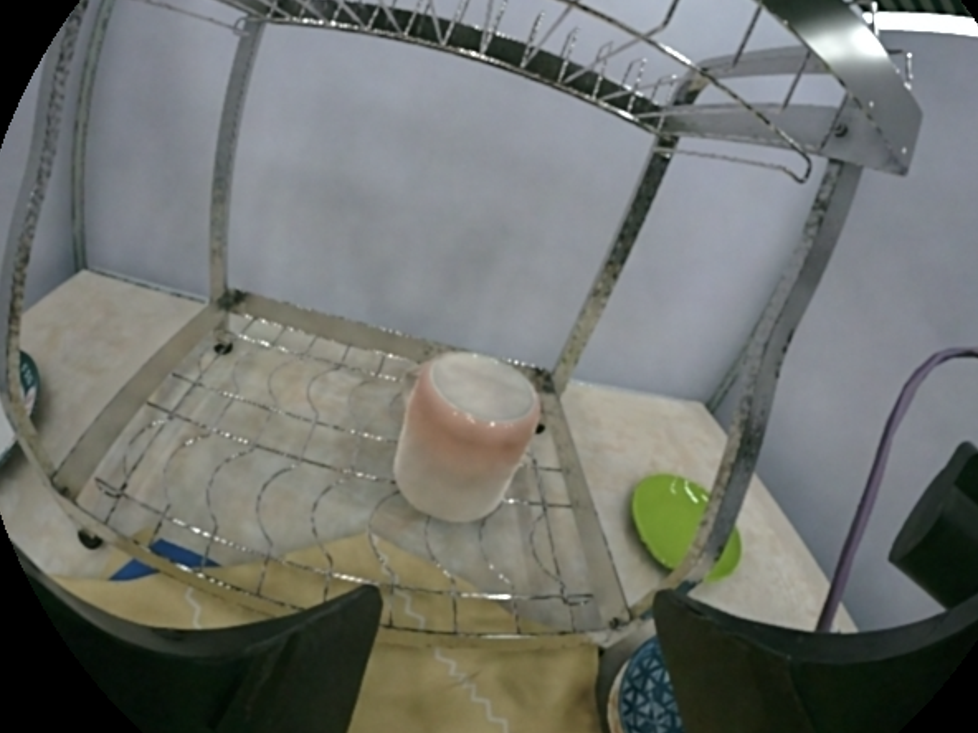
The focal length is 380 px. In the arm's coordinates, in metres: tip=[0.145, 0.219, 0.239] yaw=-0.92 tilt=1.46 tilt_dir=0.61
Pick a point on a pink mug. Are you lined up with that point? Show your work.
Pink mug: at (471, 438)
Spot straight below the gripper: (431, 675)
Error right in the picture: about -0.016 m (measured in the arm's xy plane; from this camera angle, the point appears right of the landing spot)
Error up in the picture: about 0.105 m
Picture right, in the arm's axes = (cos(yaw), sin(yaw)) = (cos(-0.92), sin(-0.92)) = (0.606, -0.796)
Picture up, in the arm's axes = (-sin(yaw), cos(yaw)) = (0.796, 0.606)
Move = error right * picture right + error up * picture up = -0.016 * (0.606, -0.796) + 0.105 * (0.796, 0.606) = (0.074, 0.076) m
New position = tip + move = (0.145, 0.219) + (0.074, 0.076) = (0.219, 0.295) m
Distance to move = sqrt(0.074^2 + 0.076^2) = 0.106 m
Lined up (within 0.02 m)? 0.106 >= 0.02, so no
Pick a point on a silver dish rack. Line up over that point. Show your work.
Silver dish rack: at (846, 131)
Spot straight below the gripper: (431, 675)
Error right in the picture: about 0.090 m
Error up in the picture: about 0.090 m
Picture right, in the arm's axes = (cos(yaw), sin(yaw)) = (cos(-0.92), sin(-0.92)) = (0.606, -0.796)
Picture up, in the arm's axes = (-sin(yaw), cos(yaw)) = (0.796, 0.606)
Move = error right * picture right + error up * picture up = 0.090 * (0.606, -0.796) + 0.090 * (0.796, 0.606) = (0.126, -0.017) m
New position = tip + move = (0.145, 0.219) + (0.126, -0.017) = (0.271, 0.202) m
Distance to move = sqrt(0.126^2 + (-0.017)^2) = 0.127 m
Already lined up (within 0.02 m)? 0.127 >= 0.02, so no
